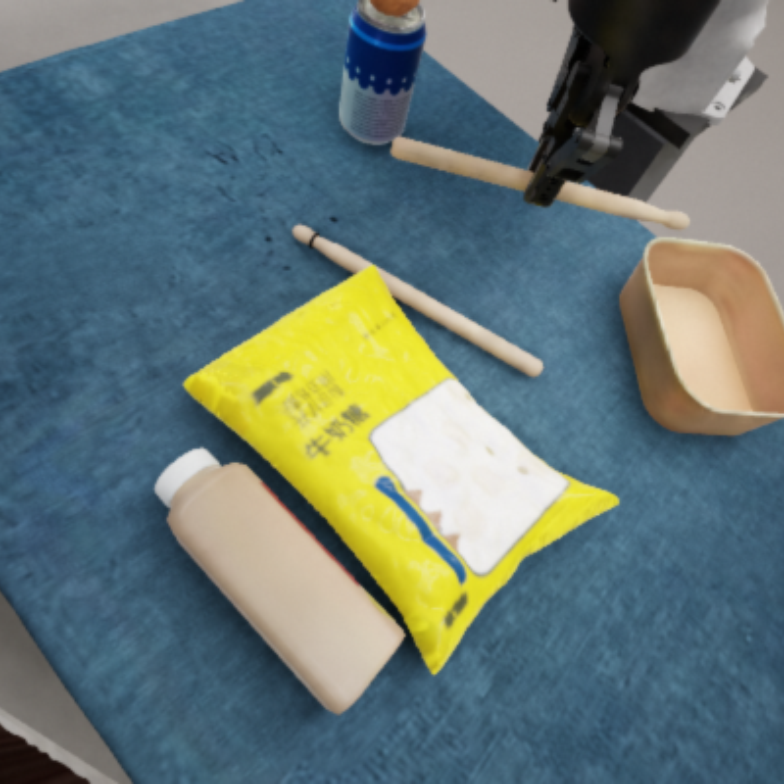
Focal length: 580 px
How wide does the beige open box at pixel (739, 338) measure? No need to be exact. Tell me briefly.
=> Looks like 13 cm.
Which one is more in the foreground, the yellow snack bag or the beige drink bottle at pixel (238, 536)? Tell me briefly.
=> Closer: the beige drink bottle
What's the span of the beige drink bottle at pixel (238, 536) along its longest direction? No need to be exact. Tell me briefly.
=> Probably 15 cm.
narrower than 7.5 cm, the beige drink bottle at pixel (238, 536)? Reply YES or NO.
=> YES
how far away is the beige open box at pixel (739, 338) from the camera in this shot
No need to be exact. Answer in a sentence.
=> The camera is 51 cm from the beige open box at pixel (739, 338).
